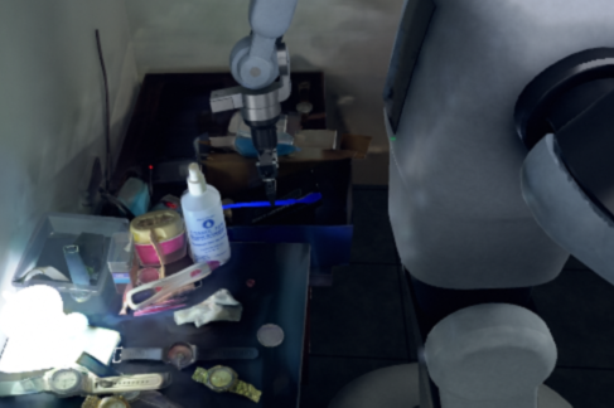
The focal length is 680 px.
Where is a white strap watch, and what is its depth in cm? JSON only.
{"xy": [59, 382], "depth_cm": 104.8}
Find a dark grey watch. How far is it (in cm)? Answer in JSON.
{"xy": [188, 357], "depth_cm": 111.3}
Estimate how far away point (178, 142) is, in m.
1.774
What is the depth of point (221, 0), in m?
1.873
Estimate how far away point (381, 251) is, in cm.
202.9
